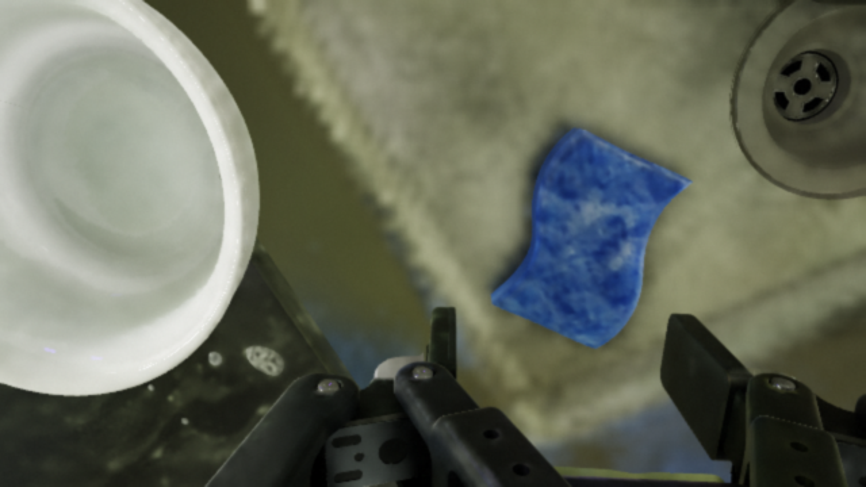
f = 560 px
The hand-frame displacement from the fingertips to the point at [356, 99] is 8.7 centimetres to the left, 6.2 centimetres up and 17.0 centimetres forward.
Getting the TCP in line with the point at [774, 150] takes 14.9 centimetres to the right and 3.5 centimetres up.
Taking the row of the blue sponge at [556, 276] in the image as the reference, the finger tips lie below it.
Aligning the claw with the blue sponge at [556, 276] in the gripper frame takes 2.8 centimetres to the right and 3.5 centimetres down.
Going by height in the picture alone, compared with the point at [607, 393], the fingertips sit higher.
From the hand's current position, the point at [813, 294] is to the right.
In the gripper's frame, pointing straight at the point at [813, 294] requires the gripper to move down.
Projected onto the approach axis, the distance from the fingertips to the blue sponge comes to 15.1 centimetres.
